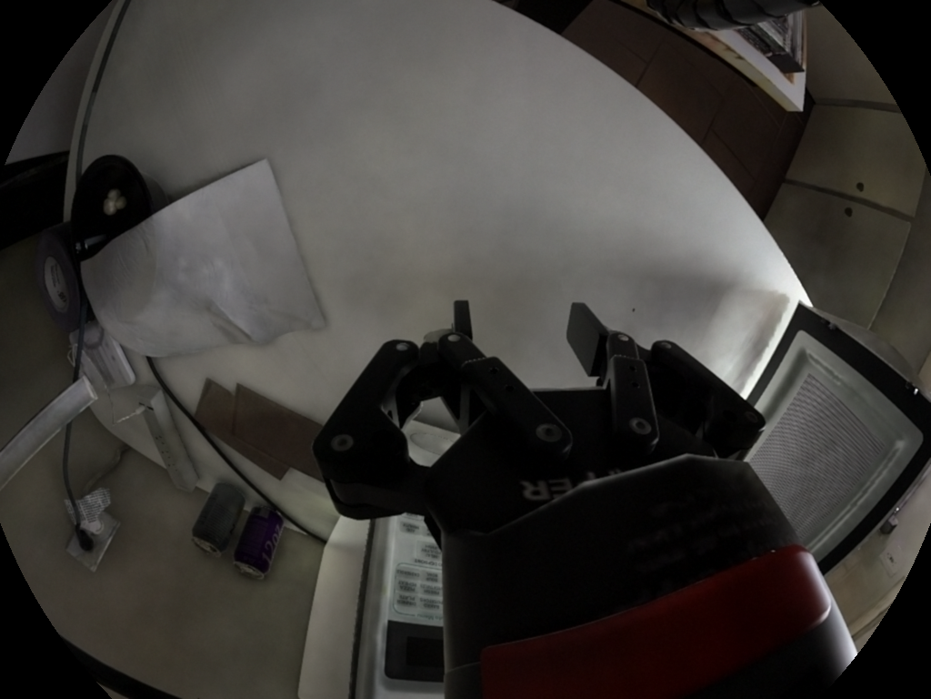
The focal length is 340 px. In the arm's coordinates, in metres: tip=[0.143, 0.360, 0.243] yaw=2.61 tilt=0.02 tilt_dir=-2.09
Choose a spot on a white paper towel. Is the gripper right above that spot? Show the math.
White paper towel: at (197, 306)
Going straight down, the gripper lands at: (487, 251)
Error right in the picture ≈ -0.300 m
Error up in the picture ≈ -0.036 m
Picture right, in the arm's axes = (cos(yaw), sin(yaw)) = (cos(2.61), sin(2.61)) = (-0.862, 0.507)
Picture up, in the arm's axes = (-sin(yaw), cos(yaw)) = (-0.507, -0.862)
Move = error right × picture right + error up × picture up = -0.300 × (-0.862, 0.507) + (-0.036) × (-0.507, -0.862) = (0.277, -0.121) m
Goal = tip + move = (0.143, 0.360) + (0.277, -0.121) = (0.420, 0.239) m
Length of the move = √(0.277² + (-0.121)²) = 0.302 m
Lined up (within 0.02 m)? 0.302 ≥ 0.02, so no
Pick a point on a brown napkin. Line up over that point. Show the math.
Brown napkin: at (218, 406)
Going straight down, the gripper lands at: (487, 251)
Error right in the picture ≈ -0.346 m
Error up in the picture ≈ -0.189 m
Picture right, in the arm's axes = (cos(yaw), sin(yaw)) = (cos(2.61), sin(2.61)) = (-0.862, 0.507)
Picture up, in the arm's axes = (-sin(yaw), cos(yaw)) = (-0.507, -0.862)
Move = error right × picture right + error up × picture up = -0.346 × (-0.862, 0.507) + (-0.189) × (-0.507, -0.862) = (0.394, -0.013) m
Goal = tip + move = (0.143, 0.360) + (0.394, -0.013) = (0.537, 0.347) m
Length of the move = √(0.394² + (-0.013)²) = 0.394 m
Lined up already (within 0.02 m)? 0.394 ≥ 0.02, so no
